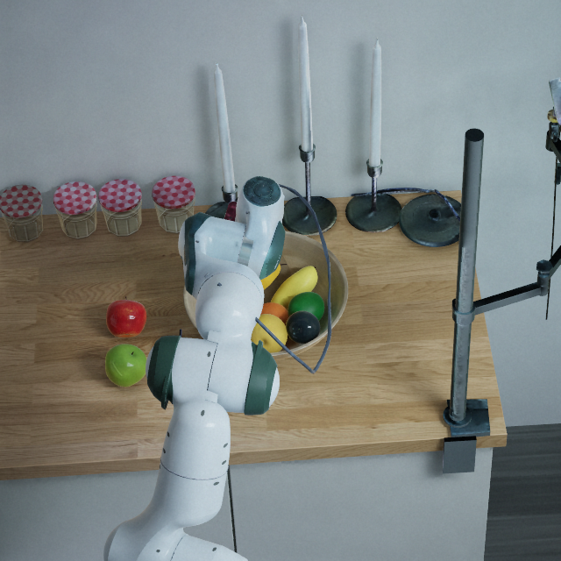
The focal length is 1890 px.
Prompt: The glass jar seen at column 26, row 229 is further than the point at column 225, row 327 by how much? Give it in metres. A rough figure will do. Leave out the unit.
Response: 0.8

Prompt: The dark round fruit seen at column 304, row 325 is further than the point at column 200, row 468 by how much? Give it in metres. A rough figure will do. Leave out the unit.
Response: 0.6

Prompt: Which sits further from the lens, the point at column 220, row 222 or the dark candle holder seen at column 323, row 209?
Response: dark candle holder seen at column 323, row 209

